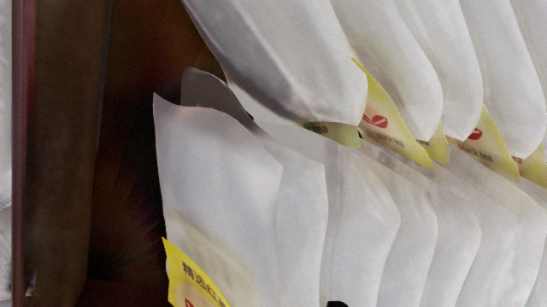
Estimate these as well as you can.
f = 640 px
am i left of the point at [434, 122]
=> Yes
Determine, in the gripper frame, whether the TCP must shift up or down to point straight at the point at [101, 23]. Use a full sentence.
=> To aim directly at the point at [101, 23], the end effector must shift, in its own frame, up.
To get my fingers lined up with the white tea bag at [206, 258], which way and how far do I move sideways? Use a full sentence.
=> Relative to the jaws, the side-to-side position of the white tea bag at [206, 258] is 12mm left.
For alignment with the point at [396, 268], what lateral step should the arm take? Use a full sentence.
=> The off-center distance of the point at [396, 268] from the gripper centerline is 26mm right.
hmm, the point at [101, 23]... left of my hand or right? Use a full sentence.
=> Relative to the end effector, the point at [101, 23] falls on the left.
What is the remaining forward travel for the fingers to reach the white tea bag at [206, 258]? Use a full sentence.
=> The remaining forward travel before the fingers are even with the white tea bag at [206, 258] is 27mm.
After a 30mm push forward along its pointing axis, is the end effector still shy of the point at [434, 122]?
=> No
